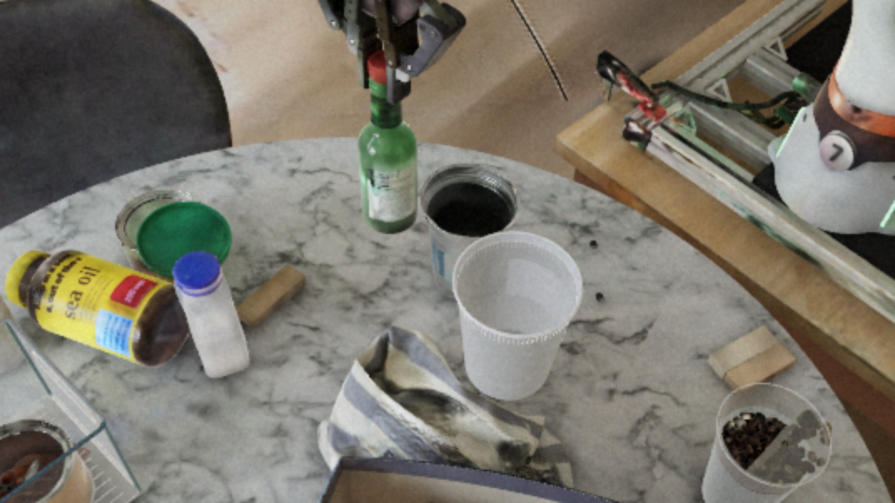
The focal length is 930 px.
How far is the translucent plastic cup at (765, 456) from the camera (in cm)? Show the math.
True span ≈ 9.1 cm
Edges: (713, 445), (822, 469)
Span in pixels = √((822 - 713)² + (469 - 445)²) = 112 px
Depth = focal length · true span / span in pixels = 930 · 9.1 / 112 = 75.6 cm
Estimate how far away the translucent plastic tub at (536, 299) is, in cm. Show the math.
True span ≈ 16.2 cm
Edges: (472, 384), (539, 235)
Span in pixels = √((539 - 472)² + (384 - 235)²) = 163 px
Depth = focal length · true span / span in pixels = 930 · 16.2 / 163 = 92.4 cm
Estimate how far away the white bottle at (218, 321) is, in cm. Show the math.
True span ≈ 4.2 cm
Edges: (190, 331), (237, 315)
Span in pixels = √((237 - 190)² + (331 - 315)²) = 50 px
Depth = focal length · true span / span in pixels = 930 · 4.2 / 50 = 78.1 cm
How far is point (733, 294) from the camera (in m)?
1.017
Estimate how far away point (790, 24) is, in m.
1.305
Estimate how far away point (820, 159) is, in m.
1.025
